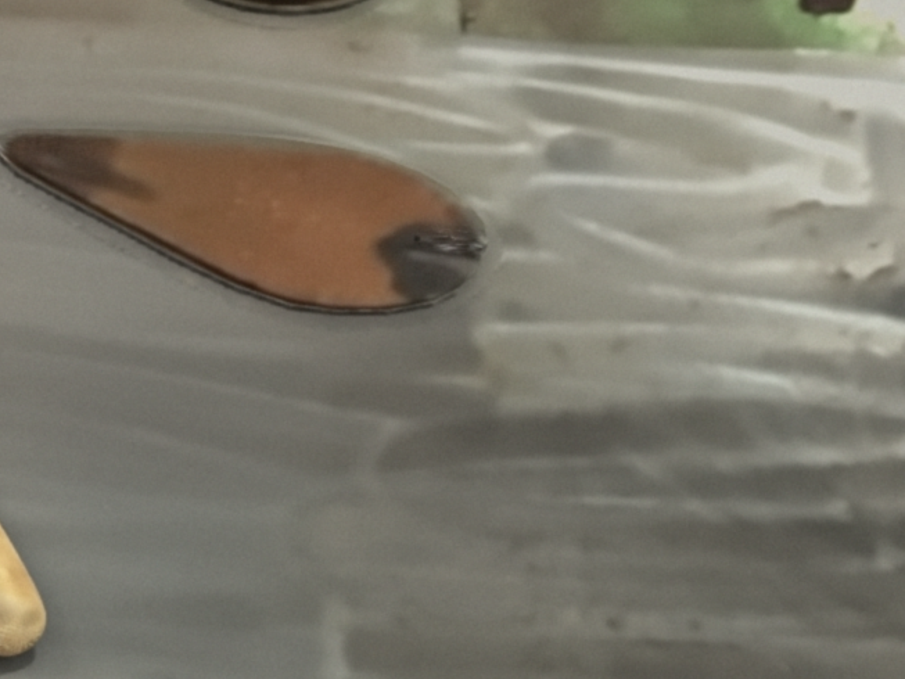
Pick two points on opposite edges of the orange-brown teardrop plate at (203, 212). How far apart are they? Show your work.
Real size ≈ 20.9 cm
Opposite edges: (40, 185), (484, 251)
Size in the image = √((484 - 40)² + (251 - 185)²) = 449 px
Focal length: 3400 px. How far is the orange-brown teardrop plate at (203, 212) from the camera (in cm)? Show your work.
Distance from the camera = focal length · real size / size in the image = 3400 · 20.9 / 449 = 158.3 cm
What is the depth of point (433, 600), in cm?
139.9
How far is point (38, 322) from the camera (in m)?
1.518
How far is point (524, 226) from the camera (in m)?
1.595
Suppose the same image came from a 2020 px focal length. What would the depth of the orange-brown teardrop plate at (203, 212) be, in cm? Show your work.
Distance from the camera = focal length · real size / size in the image = 2020 · 20.9 / 449 = 94.0 cm
